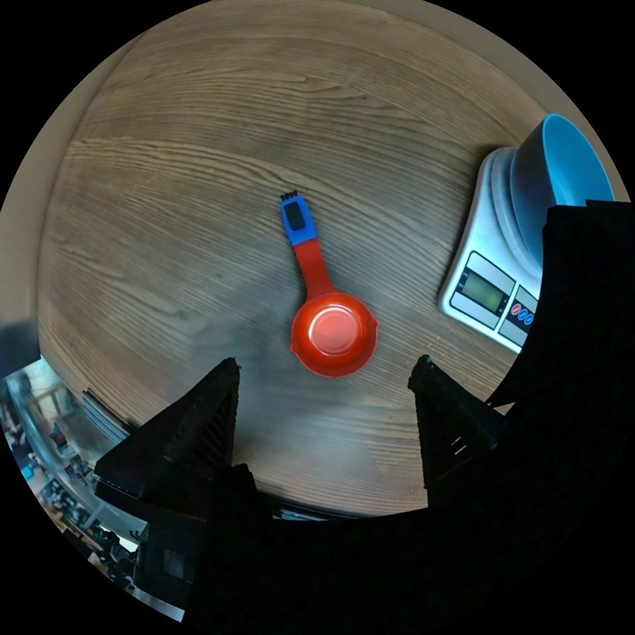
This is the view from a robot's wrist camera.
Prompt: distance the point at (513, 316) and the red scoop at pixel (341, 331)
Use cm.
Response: 18.2

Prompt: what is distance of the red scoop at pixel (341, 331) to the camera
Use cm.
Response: 19.8

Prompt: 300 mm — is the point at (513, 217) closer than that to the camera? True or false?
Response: True.

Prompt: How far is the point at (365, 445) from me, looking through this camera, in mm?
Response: 228

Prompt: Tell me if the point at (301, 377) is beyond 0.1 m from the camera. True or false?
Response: True.

